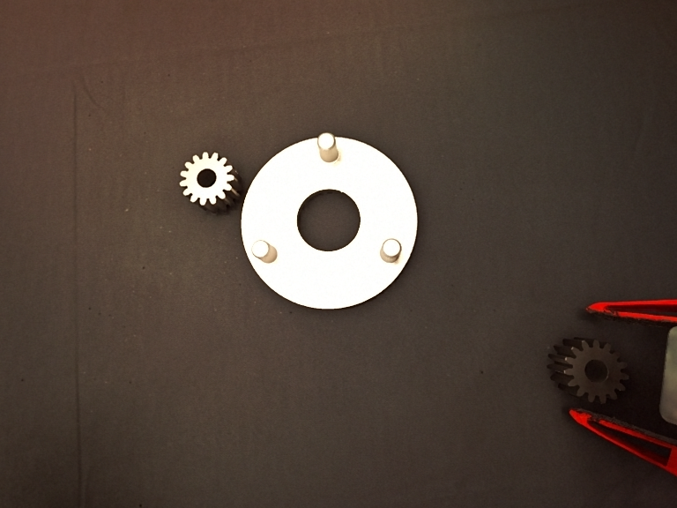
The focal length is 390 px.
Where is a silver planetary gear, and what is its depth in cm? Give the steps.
Location: (569, 360)
Edge pixels: (580, 398), (594, 339)
Span in the image = √((594 − 580)² + (398 − 339)²) = 61 px
Real span ≈ 4.2 cm
Distance = focal length × real span / span in the image = 390 × 4.2 / 61 = 26.9 cm
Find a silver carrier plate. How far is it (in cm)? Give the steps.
Location: (270, 250)
Edge pixels: (268, 284), (391, 161)
Span in the image = √((391 − 268)² + (284 − 161)²) = 174 px
Real span ≈ 13.7 cm
Distance = focal length × real span / span in the image = 390 × 13.7 / 174 = 30.7 cm
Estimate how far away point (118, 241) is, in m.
0.320
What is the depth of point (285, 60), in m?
0.337
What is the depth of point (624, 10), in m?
0.328
